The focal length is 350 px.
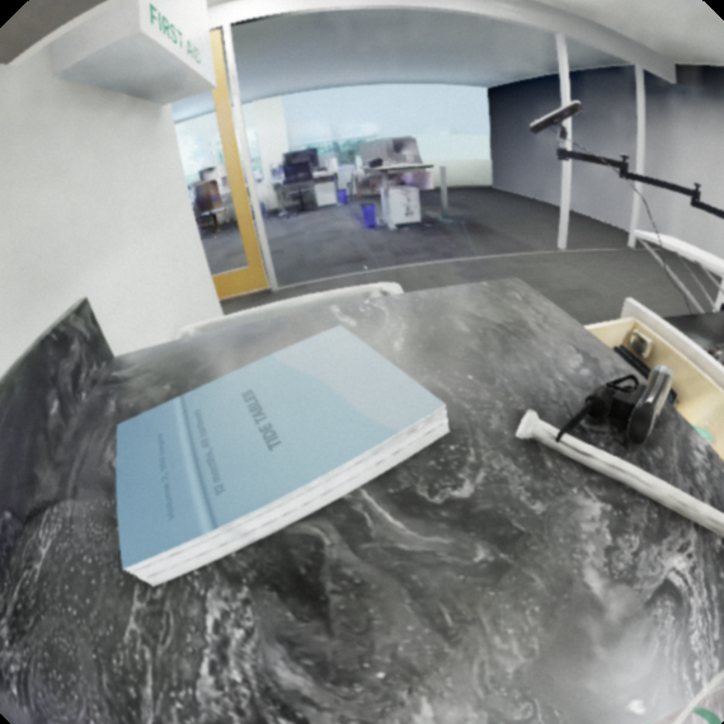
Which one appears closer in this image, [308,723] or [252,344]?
[308,723]

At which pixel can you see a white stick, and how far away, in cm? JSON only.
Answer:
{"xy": [720, 526], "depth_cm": 11.5}

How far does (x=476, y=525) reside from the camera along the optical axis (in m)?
0.18

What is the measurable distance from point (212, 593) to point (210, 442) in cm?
10.4

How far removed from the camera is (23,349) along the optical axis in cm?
24.5

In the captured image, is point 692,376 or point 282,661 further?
point 692,376

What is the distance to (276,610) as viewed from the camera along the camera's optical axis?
0.480ft

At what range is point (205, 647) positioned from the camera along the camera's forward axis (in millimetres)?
126

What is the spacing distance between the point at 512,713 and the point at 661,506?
0.520 feet

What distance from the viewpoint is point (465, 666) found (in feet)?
0.37

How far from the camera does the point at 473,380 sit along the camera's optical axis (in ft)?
0.94

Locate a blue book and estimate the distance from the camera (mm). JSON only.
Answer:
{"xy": [334, 391], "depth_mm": 251}

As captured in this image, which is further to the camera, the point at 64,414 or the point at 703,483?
the point at 64,414

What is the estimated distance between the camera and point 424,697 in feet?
0.33

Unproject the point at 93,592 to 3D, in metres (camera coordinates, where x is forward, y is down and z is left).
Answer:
(0.144, 0.152, 0.181)

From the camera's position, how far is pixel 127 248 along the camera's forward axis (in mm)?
499

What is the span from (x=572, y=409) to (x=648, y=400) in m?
0.07

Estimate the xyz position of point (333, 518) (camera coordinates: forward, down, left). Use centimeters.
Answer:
(19.4, 9.5, 1.7)

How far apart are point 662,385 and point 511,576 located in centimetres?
18.4
